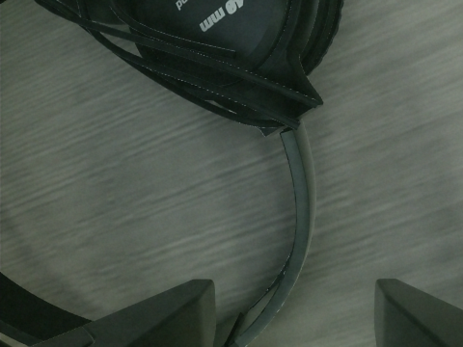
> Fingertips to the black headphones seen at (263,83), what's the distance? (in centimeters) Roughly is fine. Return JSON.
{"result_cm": 8}
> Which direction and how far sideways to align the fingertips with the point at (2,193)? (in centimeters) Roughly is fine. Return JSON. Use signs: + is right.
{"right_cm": -13}
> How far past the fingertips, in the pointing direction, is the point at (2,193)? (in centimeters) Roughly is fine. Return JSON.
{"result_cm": 15}
